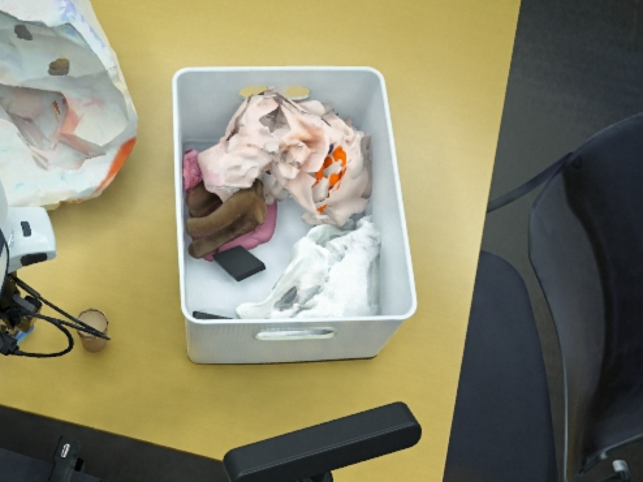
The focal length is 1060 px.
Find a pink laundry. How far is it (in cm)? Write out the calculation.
Position in the image: (268, 141)
Endpoints: (225, 135), (372, 175)
Size in the image = √((372 − 225)² + (175 − 135)²) = 152 px
Real size ≈ 21.2 cm
Depth = focal length × real size ÷ size in the image = 1060 × 21.2 ÷ 152 = 147.8 cm
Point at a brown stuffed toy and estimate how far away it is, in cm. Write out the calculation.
Position in the image: (246, 202)
Endpoints: (187, 219), (265, 217)
Size in the image = √((265 − 187)² + (219 − 217)²) = 78 px
Real size ≈ 10.5 cm
Depth = focal length × real size ÷ size in the image = 1060 × 10.5 ÷ 78 = 142.7 cm
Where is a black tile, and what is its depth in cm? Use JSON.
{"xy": [247, 267], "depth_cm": 145.3}
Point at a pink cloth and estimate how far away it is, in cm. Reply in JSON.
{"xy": [257, 239], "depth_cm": 147.8}
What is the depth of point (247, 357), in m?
1.39
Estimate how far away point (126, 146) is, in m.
1.48
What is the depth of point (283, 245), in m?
1.49
